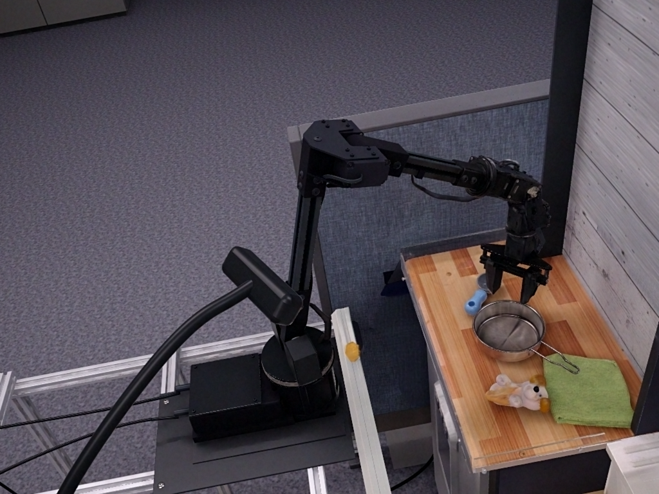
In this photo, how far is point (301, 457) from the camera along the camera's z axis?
0.858 m

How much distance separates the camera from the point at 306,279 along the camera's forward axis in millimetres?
794

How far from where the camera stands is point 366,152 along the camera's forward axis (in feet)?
2.268

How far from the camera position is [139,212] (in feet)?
7.778

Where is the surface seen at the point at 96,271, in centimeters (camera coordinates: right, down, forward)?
(-73.6, 7.6, 215.4)

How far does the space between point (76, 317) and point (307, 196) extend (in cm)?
148.9

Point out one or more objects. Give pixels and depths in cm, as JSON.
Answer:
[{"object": "silver metal pan", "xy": [524, 329], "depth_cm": 96.2}]

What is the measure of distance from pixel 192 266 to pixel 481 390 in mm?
1372

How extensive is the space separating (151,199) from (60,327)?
24.42 inches

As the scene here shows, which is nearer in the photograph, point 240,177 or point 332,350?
point 332,350

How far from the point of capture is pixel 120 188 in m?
2.507

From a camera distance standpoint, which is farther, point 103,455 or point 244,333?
point 244,333

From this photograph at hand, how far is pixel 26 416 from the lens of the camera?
1089 mm

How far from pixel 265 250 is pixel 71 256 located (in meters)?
0.652

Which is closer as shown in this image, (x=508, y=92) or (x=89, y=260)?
(x=508, y=92)

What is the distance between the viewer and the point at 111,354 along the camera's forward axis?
6.124 ft

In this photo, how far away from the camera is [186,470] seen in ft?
2.836

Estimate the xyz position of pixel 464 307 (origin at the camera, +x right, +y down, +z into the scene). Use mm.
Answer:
(197, 89, 992)
